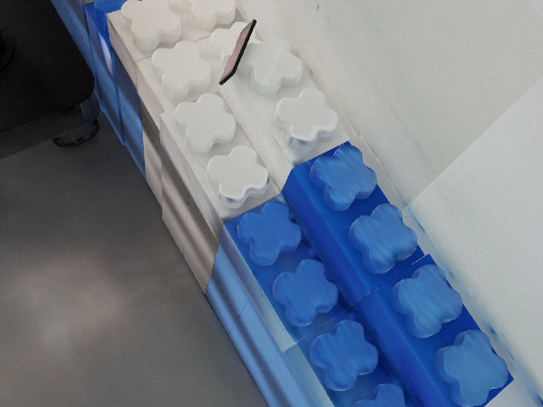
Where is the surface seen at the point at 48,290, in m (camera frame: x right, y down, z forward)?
(-0.662, 0.256, 1.980)

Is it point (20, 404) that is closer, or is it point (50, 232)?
point (20, 404)

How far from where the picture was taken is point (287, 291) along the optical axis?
1.256 metres

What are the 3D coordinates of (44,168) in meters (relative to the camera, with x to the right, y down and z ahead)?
(-0.737, -0.128, 2.108)

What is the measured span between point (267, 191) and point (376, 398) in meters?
0.507

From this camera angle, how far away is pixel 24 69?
5.842ft

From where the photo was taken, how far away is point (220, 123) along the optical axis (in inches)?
53.75

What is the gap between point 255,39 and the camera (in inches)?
57.25

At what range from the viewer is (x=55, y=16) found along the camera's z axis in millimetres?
1854

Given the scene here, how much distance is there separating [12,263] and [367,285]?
1.273 m

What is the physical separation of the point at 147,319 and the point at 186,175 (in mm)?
720

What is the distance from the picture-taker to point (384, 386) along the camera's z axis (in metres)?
1.215

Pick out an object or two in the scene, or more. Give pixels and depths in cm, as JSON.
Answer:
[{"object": "blue block", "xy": [375, 398], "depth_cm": 120.6}, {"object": "white block", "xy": [197, 158], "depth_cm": 137.7}]

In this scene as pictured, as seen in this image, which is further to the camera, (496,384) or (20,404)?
(20,404)

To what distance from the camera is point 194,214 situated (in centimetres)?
158.0

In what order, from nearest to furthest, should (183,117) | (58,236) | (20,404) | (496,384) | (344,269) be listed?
(496,384) < (344,269) < (183,117) < (20,404) < (58,236)

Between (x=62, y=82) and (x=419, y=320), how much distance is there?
49.03 inches

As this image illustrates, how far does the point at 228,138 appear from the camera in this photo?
137.9 centimetres
